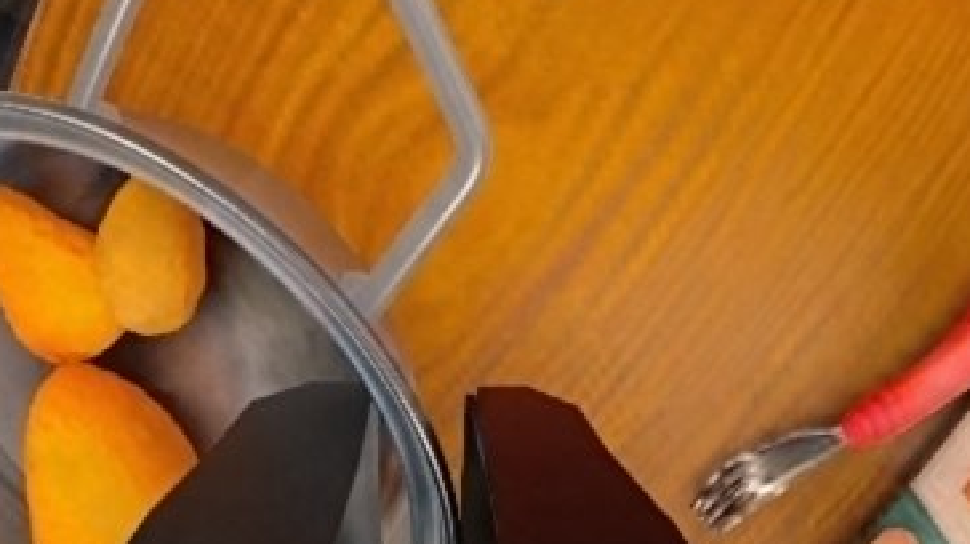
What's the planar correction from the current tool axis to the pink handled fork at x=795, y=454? The gripper should go 10.7 cm right and 6.9 cm down.
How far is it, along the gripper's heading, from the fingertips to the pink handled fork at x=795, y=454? Roughly 8.3 cm ahead of the tips.
